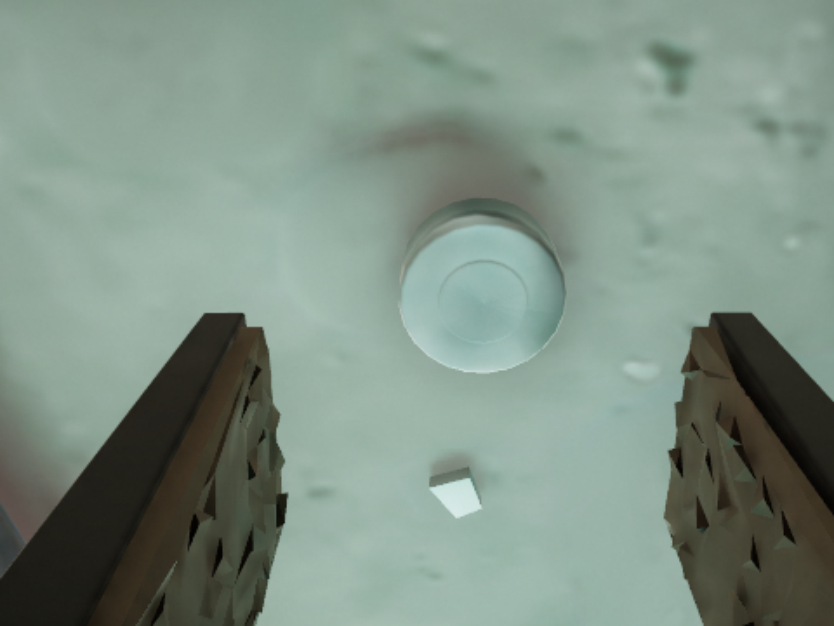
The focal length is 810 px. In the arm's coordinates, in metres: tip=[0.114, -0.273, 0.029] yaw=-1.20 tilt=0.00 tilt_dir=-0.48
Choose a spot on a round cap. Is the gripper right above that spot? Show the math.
Round cap: pixel (459, 299)
Where the gripper would land: (469, 318)
Gap right in the picture ~ -0.001 m
Gap up in the picture ~ 0.003 m
Picture right, in the arm's axes = (cos(yaw), sin(yaw)) = (cos(-1.20), sin(-1.20)) = (0.362, -0.932)
Picture up, in the arm's axes = (-sin(yaw), cos(yaw)) = (0.932, 0.362)
Move = gap right * picture right + gap up * picture up = -0.001 * (0.362, -0.932) + 0.003 * (0.932, 0.362) = (0.002, 0.002) m
Target = tip + move = (0.114, -0.273) + (0.002, 0.002) = (0.116, -0.271) m
Distance to move = sqrt(0.002**2 + 0.002**2) = 0.003 m
Lined up (within 0.02 m)? 0.003 < 0.02, so yes
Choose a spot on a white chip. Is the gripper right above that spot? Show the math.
White chip: pixel (457, 501)
Where the gripper would land: (469, 318)
Gap right in the picture ~ -0.001 m
Gap up in the picture ~ -0.037 m
Picture right, in the arm's axes = (cos(yaw), sin(yaw)) = (cos(-1.20), sin(-1.20)) = (0.362, -0.932)
Picture up, in the arm's axes = (-sin(yaw), cos(yaw)) = (0.932, 0.362)
Move = gap right * picture right + gap up * picture up = -0.001 * (0.362, -0.932) + (-0.037) * (0.932, 0.362) = (-0.035, -0.012) m
Target = tip + move = (0.114, -0.273) + (-0.035, -0.012) = (0.079, -0.285) m
Distance to move = sqrt((-0.035)**2 + (-0.012)**2) = 0.037 m
Lined up (within 0.02 m)? 0.037 >= 0.02, so no
